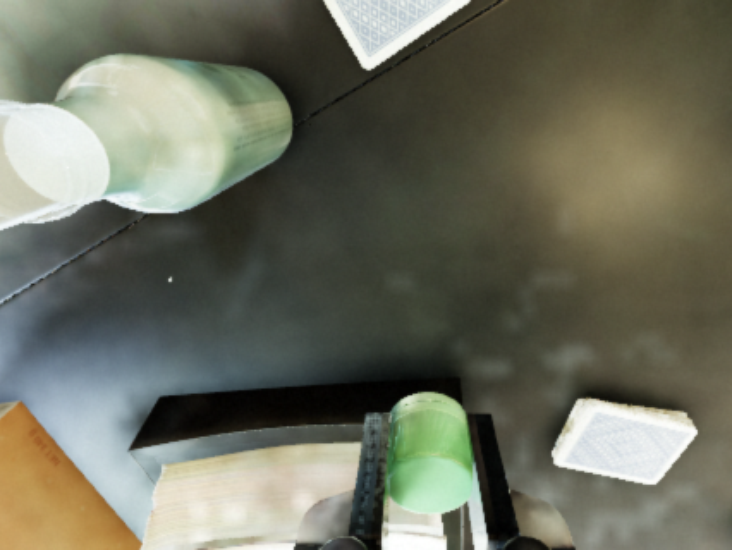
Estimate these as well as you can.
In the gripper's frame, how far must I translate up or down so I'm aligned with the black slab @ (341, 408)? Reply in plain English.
In the tool frame, the vertical correction needed to align with the black slab @ (341, 408) is 9.8 cm down.
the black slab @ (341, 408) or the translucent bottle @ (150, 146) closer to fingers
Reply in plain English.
From the fingertips, the nearer of the black slab and the translucent bottle @ (150, 146) is the translucent bottle.
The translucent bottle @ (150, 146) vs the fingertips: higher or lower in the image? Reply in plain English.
The translucent bottle @ (150, 146) is higher in the image.
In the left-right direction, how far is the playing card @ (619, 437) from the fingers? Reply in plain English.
Measured left/right from the fingertips, the playing card @ (619, 437) sits 14.9 cm right.
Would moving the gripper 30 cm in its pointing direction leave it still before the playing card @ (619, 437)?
No
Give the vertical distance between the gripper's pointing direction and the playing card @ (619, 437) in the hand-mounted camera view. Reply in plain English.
To bring the jaws onto the playing card @ (619, 437) vertically in the wrist view, the gripper should travel 13.9 cm down.
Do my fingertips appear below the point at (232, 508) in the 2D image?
No.
